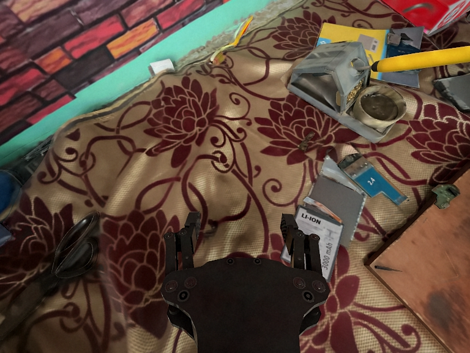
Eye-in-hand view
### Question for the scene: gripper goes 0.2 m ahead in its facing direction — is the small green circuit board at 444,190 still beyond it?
No

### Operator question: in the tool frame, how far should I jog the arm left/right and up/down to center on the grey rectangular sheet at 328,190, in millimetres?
Right: 129 mm and down: 33 mm

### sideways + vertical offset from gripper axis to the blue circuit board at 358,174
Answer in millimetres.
Right: 175 mm and down: 15 mm

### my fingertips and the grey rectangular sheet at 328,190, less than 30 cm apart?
Yes

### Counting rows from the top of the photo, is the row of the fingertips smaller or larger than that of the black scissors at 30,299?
Smaller

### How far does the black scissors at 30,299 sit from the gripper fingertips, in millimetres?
Approx. 304 mm

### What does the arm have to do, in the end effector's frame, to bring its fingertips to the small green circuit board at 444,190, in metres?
Right: 0.265 m, down: 0.019 m and forward: 0.074 m

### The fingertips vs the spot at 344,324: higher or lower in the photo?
Higher

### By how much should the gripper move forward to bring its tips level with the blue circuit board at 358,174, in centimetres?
Approx. 11.1 cm

